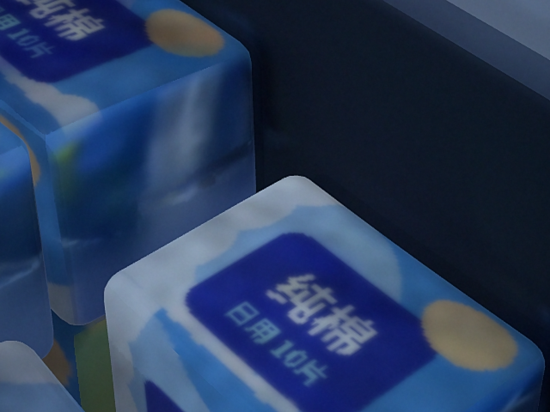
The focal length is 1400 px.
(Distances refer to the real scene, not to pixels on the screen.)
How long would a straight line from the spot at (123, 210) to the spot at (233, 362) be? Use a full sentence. The estimated distance from the spot at (233, 362) to the spot at (123, 210) is 3.4 in.
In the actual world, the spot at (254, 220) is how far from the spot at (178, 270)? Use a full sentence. Measured point to point, the spot at (254, 220) and the spot at (178, 270) are 1.2 in apart.
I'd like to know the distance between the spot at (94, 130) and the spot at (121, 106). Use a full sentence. The 3D distance between the spot at (94, 130) and the spot at (121, 106) comes to 0.5 in.
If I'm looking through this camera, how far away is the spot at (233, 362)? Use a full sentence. The spot at (233, 362) appears at a camera distance of 15.3 in.
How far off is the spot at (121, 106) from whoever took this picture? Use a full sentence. The z-distance from the camera to the spot at (121, 106) is 17.0 in.
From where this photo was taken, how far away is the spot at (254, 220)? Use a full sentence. As far as I can tell, the spot at (254, 220) is 17.0 in from the camera.
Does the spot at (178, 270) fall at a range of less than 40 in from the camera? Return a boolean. True
